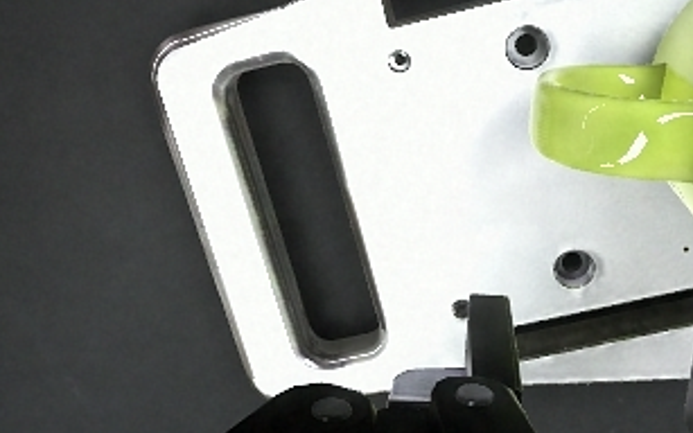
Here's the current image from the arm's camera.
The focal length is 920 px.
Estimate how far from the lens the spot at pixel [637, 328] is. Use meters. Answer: The spot at pixel [637, 328] sits about 0.29 m away.
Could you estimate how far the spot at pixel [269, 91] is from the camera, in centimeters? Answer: 30 cm from the camera.
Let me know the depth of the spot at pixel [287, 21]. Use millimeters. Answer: About 272 mm.
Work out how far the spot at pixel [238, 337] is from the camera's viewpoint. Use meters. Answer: Roughly 0.30 m from the viewpoint.
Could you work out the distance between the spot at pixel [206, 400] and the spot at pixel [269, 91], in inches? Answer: I get 4 in.
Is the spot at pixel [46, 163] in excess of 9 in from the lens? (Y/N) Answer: Y
